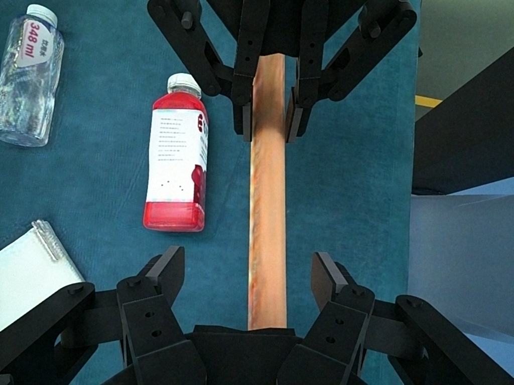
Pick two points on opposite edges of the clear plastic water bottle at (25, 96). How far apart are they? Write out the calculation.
True size ≈ 16.5 cm
Edge pixels: (17, 144), (39, 14)
Size in pixels = sqrt((39 - 17)^2 + (144 - 14)^2) = 132 px
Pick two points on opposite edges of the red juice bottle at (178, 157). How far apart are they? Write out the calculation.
True size ≈ 6.6 cm
Edge pixels: (149, 156), (206, 158)
Size in pixels = sqrt((206 - 149)^2 + (158 - 156)^2) = 57 px
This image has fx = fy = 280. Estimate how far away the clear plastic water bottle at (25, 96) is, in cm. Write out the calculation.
Depth = focal length * true size / size in pixels = 280 * 16.5 / 132 = 35.0 cm
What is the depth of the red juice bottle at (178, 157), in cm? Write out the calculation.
Depth = focal length * true size / size in pixels = 280 * 6.6 / 57 = 32.4 cm
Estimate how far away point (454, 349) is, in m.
0.08
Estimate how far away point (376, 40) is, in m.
0.14
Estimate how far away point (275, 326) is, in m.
0.18
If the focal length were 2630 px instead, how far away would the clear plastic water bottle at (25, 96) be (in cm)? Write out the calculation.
Depth = focal length * true size / size in pixels = 2630 * 16.5 / 132 = 328.8 cm
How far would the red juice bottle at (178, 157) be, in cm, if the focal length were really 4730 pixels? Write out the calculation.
Depth = focal length * true size / size in pixels = 4730 * 6.6 / 57 = 547.7 cm
